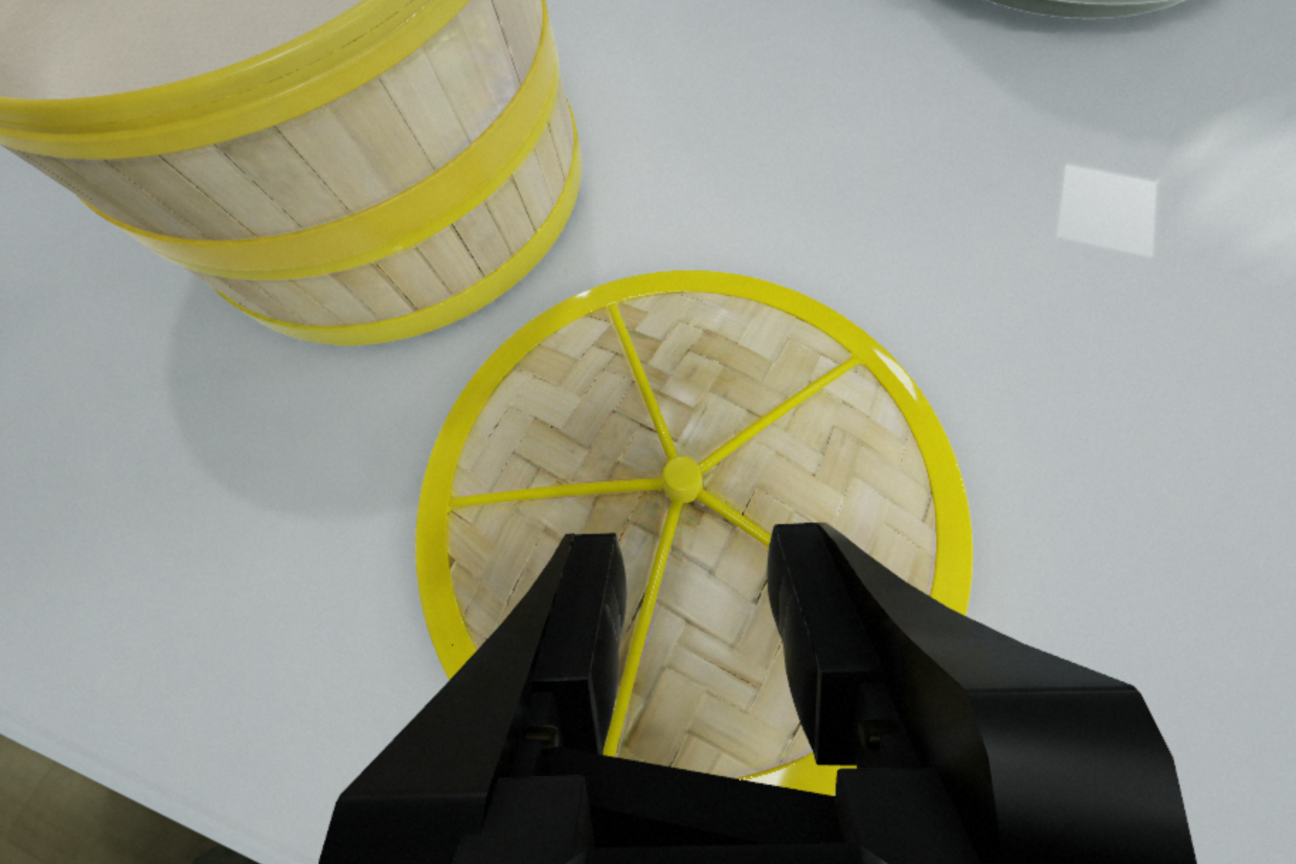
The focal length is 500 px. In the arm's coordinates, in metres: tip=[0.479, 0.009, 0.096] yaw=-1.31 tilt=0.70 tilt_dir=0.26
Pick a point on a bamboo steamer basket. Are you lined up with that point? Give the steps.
Bamboo steamer basket: at (374, 91)
Going straight down, the gripper lands at: (695, 576)
Offset right in the picture ≈ -0.090 m
Offset up in the picture ≈ 0.144 m
Picture right, in the arm's axes = (cos(yaw), sin(yaw)) = (cos(-1.31), sin(-1.31)) = (0.258, -0.966)
Picture up, in the arm's axes = (-sin(yaw), cos(yaw)) = (0.966, 0.258)
Move = offset right · picture right + offset up · picture up = -0.090 · (0.258, -0.966) + 0.144 · (0.966, 0.258) = (0.116, 0.124) m
New position = tip + move = (0.479, 0.009) + (0.116, 0.124) = (0.595, 0.133) m
Length of the move = √(0.116² + 0.124²) = 0.170 m
Lined up (within 0.02 m)? 0.170 ≥ 0.02, so no
